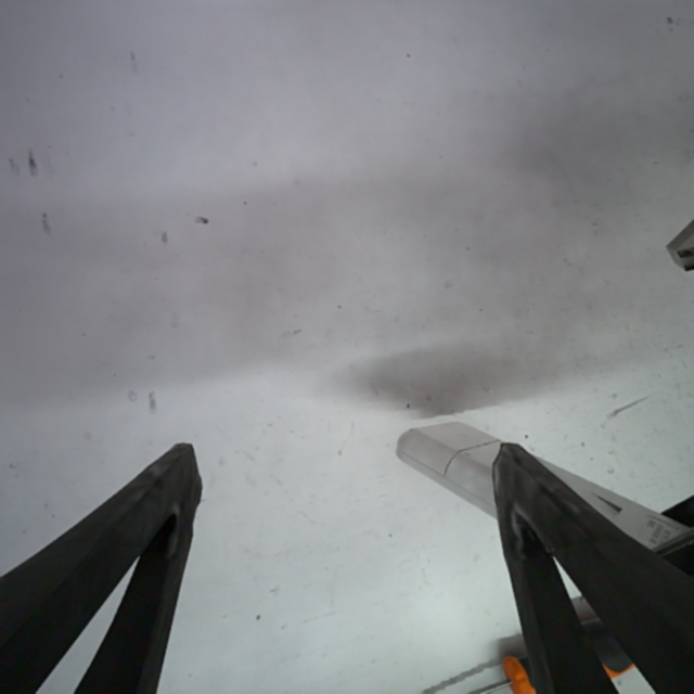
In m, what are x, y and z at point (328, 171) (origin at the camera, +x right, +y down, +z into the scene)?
(-0.012, -0.113, 0.260)

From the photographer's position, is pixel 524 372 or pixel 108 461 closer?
pixel 108 461

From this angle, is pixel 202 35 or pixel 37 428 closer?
pixel 37 428

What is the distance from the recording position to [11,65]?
23.7 cm

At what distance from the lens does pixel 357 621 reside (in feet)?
0.724

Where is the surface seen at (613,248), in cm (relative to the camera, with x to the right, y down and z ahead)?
(19.0, -7.0, 28.8)

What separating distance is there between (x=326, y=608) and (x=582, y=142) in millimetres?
356

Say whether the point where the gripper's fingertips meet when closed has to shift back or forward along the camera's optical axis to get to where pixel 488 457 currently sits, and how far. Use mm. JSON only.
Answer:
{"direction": "forward", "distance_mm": 70}

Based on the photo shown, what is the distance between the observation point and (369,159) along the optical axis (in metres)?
0.266

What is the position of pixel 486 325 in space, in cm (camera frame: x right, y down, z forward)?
(9.0, -1.4, 26.2)

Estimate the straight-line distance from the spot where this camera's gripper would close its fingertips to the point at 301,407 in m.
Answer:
0.136

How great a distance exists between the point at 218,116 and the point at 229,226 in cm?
7.3

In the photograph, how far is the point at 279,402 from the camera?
0.232 m

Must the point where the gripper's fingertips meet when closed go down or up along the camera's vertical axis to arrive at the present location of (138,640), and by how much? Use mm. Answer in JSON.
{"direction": "down", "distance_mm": 27}

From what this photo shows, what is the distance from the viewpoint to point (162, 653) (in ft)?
0.270

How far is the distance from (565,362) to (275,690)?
25.4 centimetres

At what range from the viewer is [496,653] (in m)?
0.230

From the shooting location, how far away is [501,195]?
0.279 meters

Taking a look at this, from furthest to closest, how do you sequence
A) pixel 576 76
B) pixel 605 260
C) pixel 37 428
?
1. pixel 576 76
2. pixel 605 260
3. pixel 37 428

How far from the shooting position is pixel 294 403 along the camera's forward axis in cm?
23.3

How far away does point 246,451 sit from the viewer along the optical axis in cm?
22.5

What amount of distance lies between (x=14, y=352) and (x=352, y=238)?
19.8 cm

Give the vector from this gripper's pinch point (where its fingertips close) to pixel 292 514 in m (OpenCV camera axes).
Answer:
(-0.030, 0.064, 0.123)

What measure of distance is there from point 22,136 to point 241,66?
0.136 m

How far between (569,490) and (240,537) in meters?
0.188

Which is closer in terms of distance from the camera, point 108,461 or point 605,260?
point 108,461

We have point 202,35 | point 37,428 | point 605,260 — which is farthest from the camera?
point 605,260
